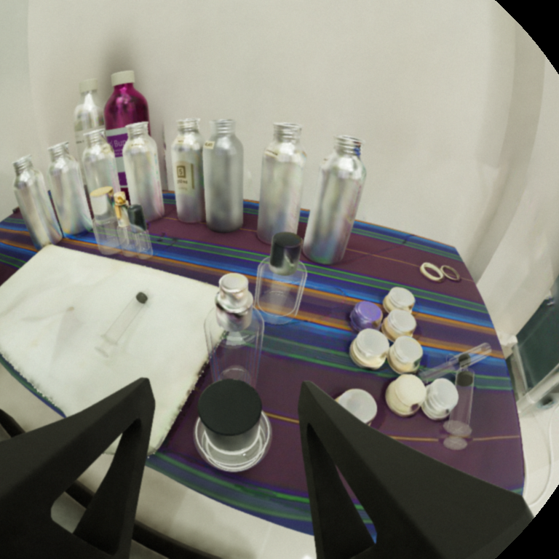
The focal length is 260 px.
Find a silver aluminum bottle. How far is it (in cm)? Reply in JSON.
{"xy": [217, 152], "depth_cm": 28.2}
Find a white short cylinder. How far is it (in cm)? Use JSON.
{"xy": [405, 349], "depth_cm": 18.2}
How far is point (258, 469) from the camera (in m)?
0.133
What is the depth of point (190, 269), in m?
0.290
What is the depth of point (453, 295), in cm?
25.5
